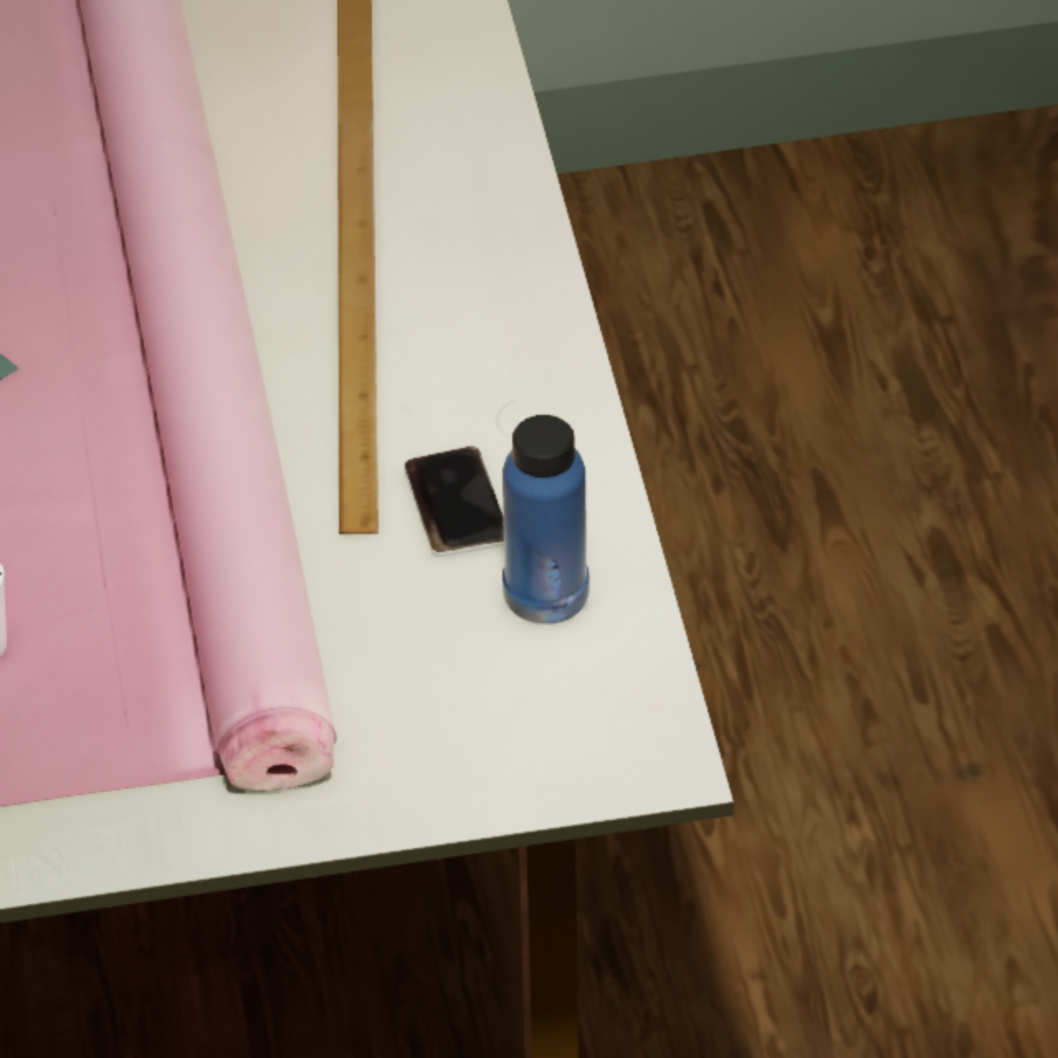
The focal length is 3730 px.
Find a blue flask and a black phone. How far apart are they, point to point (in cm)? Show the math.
Blue flask: pixel (539, 595), depth ≈ 403.7 cm
Black phone: pixel (448, 478), depth ≈ 421.6 cm
Difference across the image ≈ 16.5 cm
Depth difference = 421.6 − 403.7 = 17.9 cm
Distance = √(difference across the image² + depth difference²) = √(16.5² + 17.9²) = 24.3 cm
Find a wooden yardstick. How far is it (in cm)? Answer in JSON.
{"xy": [351, 104], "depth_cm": 469.1}
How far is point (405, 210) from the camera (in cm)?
455.6
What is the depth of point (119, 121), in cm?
455.8
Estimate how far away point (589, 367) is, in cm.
435.6
